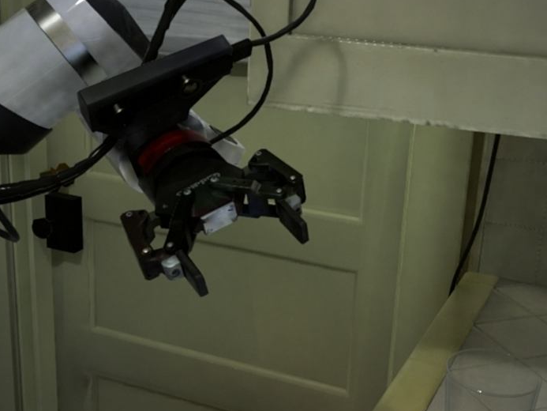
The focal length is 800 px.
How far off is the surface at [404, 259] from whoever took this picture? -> ~135.6 centimeters
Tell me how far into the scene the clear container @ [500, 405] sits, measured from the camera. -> ~67.7 centimeters
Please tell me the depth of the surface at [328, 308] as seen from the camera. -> ~159.4 centimeters
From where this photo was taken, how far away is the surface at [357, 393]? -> ~160.1 centimeters
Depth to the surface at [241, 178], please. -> ~68.5 centimeters
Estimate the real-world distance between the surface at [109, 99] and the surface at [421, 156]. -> ~75.1 centimeters
